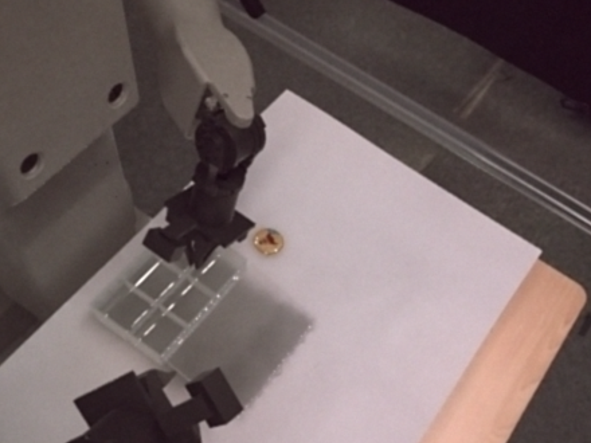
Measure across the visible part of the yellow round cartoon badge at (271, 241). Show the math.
Actual size ~ 4.3 cm
Opposite edges: (253, 241), (283, 241)
Size in the image = 283 - 253 = 30 px
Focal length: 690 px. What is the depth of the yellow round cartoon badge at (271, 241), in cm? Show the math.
Distance = focal length * actual size / size in the image = 690 * 4.3 / 30 = 98.9 cm
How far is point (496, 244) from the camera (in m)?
1.068
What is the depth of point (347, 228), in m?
1.047
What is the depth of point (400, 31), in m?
2.139
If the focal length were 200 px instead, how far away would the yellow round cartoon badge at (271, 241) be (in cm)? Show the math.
Distance = focal length * actual size / size in the image = 200 * 4.3 / 30 = 28.7 cm
